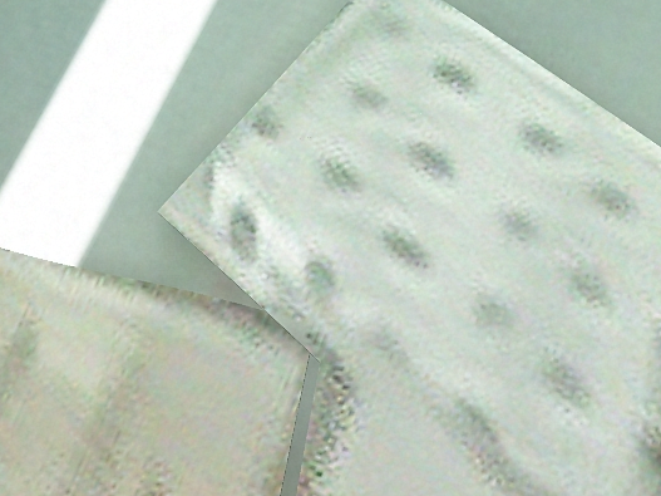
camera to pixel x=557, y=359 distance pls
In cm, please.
38.4 cm

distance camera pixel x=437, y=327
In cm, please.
39.1 cm

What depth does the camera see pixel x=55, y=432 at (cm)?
39.4 cm

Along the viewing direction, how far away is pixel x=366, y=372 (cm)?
38.8 cm

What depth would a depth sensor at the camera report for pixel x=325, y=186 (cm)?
41.5 cm

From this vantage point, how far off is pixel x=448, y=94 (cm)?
42.3 cm

